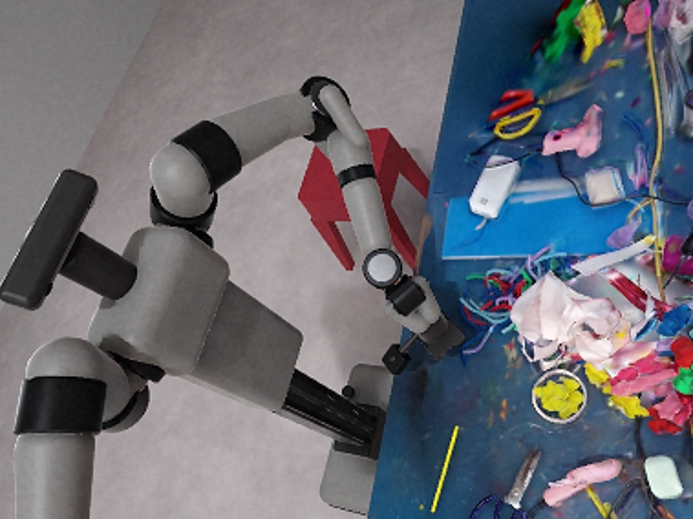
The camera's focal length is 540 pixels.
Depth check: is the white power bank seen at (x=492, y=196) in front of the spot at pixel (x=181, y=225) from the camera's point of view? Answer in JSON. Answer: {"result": false}
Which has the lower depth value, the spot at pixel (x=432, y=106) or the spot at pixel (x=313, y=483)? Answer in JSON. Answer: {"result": "spot at pixel (x=313, y=483)"}
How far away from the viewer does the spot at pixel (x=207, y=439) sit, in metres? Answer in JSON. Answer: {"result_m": 2.23}
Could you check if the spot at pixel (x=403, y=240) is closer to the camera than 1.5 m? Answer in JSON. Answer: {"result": false}
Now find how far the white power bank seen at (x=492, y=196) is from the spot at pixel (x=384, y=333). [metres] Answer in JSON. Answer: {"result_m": 1.07}
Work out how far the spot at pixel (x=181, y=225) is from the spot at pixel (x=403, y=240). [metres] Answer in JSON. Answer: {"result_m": 1.25}
